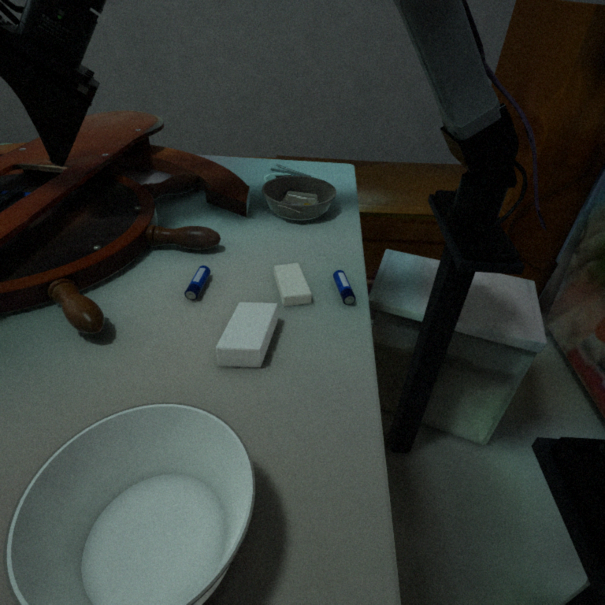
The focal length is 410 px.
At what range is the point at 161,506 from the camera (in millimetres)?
266

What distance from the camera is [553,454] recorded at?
30.4 centimetres

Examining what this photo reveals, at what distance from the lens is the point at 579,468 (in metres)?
0.287

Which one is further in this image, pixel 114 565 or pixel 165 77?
pixel 165 77

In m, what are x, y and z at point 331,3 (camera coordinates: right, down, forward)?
(0.095, -0.986, 1.358)

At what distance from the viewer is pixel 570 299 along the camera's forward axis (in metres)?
1.096

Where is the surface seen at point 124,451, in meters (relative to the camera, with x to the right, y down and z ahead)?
(-0.116, 0.097, 0.267)

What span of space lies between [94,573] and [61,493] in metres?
0.049

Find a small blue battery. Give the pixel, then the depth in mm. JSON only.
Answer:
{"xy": [191, 291], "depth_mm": 433}

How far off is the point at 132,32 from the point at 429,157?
1.179 meters

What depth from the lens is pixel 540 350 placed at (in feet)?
2.434

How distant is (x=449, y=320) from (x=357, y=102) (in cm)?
115.7

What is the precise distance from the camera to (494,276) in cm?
89.6

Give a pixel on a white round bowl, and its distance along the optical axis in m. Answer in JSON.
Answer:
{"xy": [106, 514], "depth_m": 0.261}

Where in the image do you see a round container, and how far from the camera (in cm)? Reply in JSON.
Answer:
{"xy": [312, 184], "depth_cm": 65.0}

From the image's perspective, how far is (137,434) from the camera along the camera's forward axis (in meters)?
0.268

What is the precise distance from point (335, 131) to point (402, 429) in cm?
119.3

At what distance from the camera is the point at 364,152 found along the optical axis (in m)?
1.647

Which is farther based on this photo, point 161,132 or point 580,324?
point 161,132

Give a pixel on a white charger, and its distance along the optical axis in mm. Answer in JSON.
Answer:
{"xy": [233, 349], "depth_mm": 354}

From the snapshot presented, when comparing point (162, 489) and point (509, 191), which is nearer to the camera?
point (162, 489)
